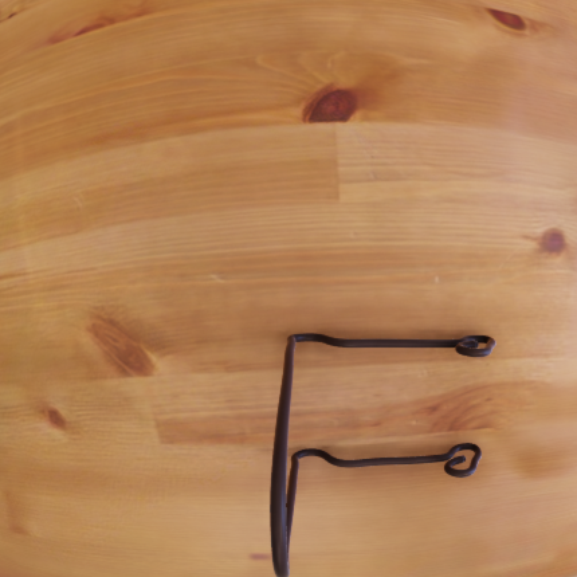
Query: Give me the depth of the black wire stand located at (x=277, y=517).
Result: From where the picture was taken, the black wire stand located at (x=277, y=517) is about 99 mm away.
Query: Checking: how far is point (x=514, y=145) from my camera right now?
Result: Point (x=514, y=145) sits 210 mm from the camera.
Query: Say the depth of point (x=366, y=177).
Result: The depth of point (x=366, y=177) is 217 mm.
Query: What's the range from the camera to point (x=168, y=477)?
Result: Relative to the camera, point (x=168, y=477) sits at a depth of 241 mm.
Query: how about point (x=393, y=66), is it farther than 110 mm from the camera
Return a boolean.
Result: true
Query: Point (x=266, y=518) vs point (x=475, y=69), which is nearer the lens?
Result: Between point (x=266, y=518) and point (x=475, y=69), the one that comes first in depth is point (x=475, y=69).
